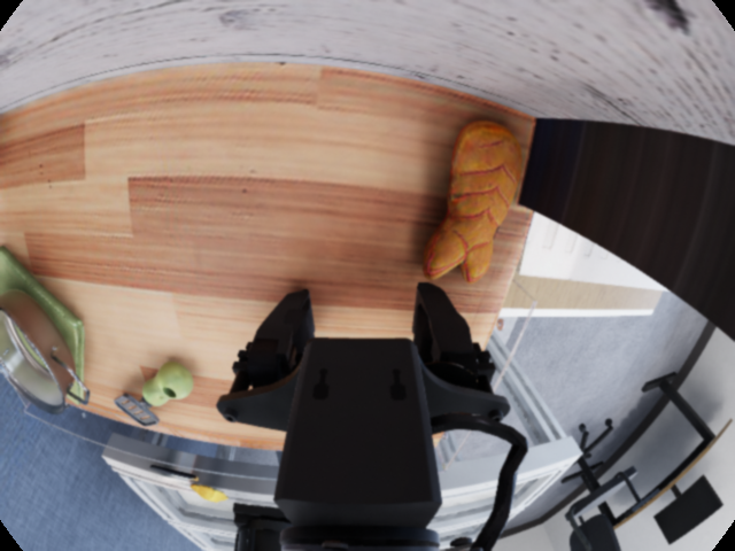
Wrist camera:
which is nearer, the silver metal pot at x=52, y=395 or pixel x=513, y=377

The silver metal pot at x=52, y=395

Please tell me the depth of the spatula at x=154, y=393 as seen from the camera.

14.7 cm

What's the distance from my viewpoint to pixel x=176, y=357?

15.5 cm

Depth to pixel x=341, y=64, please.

9.8 cm

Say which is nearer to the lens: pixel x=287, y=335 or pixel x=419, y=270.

Pixel x=287, y=335

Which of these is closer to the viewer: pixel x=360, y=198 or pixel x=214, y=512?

Pixel x=360, y=198

